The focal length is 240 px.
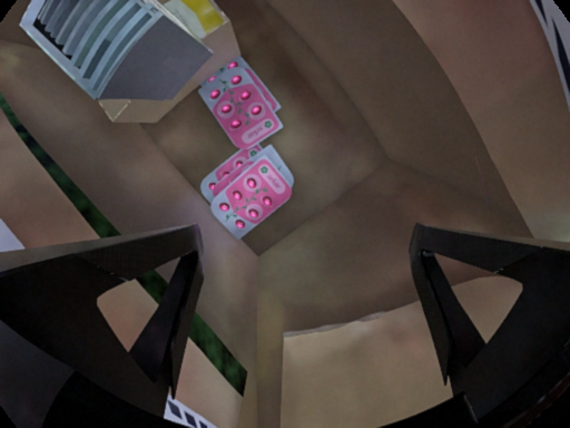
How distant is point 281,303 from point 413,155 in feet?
0.800

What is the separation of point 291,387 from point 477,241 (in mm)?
129

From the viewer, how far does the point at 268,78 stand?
308mm

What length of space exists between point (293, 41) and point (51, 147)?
0.333 m

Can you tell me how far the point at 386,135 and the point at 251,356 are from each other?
12.61 inches

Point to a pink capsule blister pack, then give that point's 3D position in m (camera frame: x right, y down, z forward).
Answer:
(226, 97), at (-0.083, -0.166, 0.302)

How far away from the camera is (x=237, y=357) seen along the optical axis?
159 mm

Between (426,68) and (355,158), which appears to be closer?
(426,68)

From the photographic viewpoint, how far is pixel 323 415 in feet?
0.317

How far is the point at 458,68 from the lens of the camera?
78mm

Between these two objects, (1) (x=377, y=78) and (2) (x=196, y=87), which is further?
(2) (x=196, y=87)

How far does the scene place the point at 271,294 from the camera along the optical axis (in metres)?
0.267

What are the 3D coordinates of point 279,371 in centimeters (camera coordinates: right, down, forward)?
(-0.4, 12.2, 15.5)

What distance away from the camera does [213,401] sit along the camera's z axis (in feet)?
0.327

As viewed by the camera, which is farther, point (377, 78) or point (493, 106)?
point (377, 78)

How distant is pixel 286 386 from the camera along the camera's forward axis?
0.391ft

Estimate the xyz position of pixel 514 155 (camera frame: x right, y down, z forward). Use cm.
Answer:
(12.4, -3.2, 8.2)

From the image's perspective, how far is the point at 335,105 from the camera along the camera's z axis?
12.95 inches
